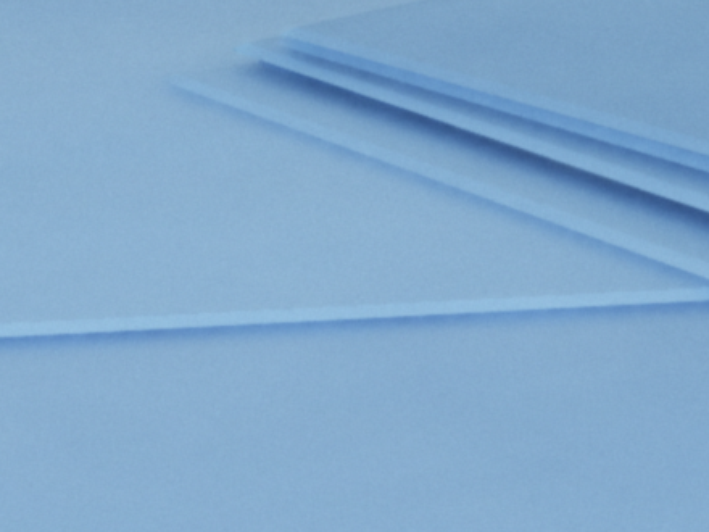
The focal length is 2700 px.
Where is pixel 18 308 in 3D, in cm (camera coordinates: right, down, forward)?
(-4.3, 0.5, 34.6)

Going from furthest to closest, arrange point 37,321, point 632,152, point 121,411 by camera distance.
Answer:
point 632,152 → point 37,321 → point 121,411

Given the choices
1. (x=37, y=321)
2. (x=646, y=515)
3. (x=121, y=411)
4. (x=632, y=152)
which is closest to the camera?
(x=646, y=515)

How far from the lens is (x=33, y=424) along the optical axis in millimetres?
311

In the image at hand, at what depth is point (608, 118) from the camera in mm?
391

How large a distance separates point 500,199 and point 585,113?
2.1 centimetres

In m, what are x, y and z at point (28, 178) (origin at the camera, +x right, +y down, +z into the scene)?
(-0.049, -0.013, 0.407)

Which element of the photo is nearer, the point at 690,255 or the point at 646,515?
the point at 646,515

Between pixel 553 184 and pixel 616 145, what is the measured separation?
0.037 ft

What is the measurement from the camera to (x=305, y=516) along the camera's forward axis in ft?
0.928

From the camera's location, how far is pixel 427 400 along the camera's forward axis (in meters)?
0.315

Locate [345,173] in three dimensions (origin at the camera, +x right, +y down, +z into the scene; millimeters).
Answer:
(-1, -14, 405)

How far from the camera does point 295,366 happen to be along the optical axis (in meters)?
0.328

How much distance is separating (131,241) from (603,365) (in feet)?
0.259

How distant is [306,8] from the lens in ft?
1.708

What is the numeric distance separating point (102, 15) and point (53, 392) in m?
0.207

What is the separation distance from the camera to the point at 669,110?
392 mm

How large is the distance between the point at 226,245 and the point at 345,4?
0.162 metres

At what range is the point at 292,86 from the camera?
17.78 inches

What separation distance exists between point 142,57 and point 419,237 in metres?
0.125

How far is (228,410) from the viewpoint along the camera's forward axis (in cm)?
31.4

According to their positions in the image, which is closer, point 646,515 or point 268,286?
point 646,515

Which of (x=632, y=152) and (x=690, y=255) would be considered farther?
(x=632, y=152)
